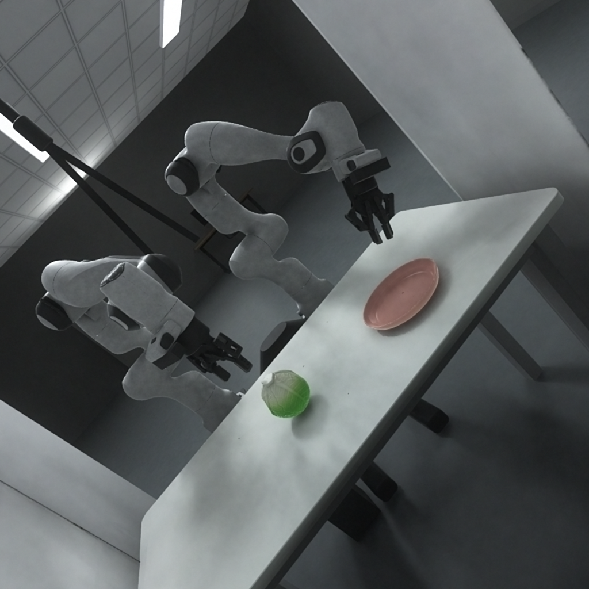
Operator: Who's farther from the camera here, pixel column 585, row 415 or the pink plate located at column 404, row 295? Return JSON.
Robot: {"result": "pixel column 585, row 415"}
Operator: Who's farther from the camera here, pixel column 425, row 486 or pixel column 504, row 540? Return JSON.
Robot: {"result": "pixel column 425, row 486"}
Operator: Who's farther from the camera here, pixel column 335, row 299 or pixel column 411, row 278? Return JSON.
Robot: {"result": "pixel column 335, row 299"}
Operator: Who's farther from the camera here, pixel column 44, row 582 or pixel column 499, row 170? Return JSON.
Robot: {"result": "pixel column 499, row 170"}
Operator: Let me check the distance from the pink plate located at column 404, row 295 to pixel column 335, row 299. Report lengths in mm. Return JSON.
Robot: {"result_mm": 324}
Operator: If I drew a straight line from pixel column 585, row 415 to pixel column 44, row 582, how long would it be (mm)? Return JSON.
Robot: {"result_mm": 1431}
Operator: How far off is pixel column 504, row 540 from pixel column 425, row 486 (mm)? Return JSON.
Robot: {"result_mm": 346}
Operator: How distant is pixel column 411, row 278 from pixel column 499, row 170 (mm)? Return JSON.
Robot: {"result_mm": 320}
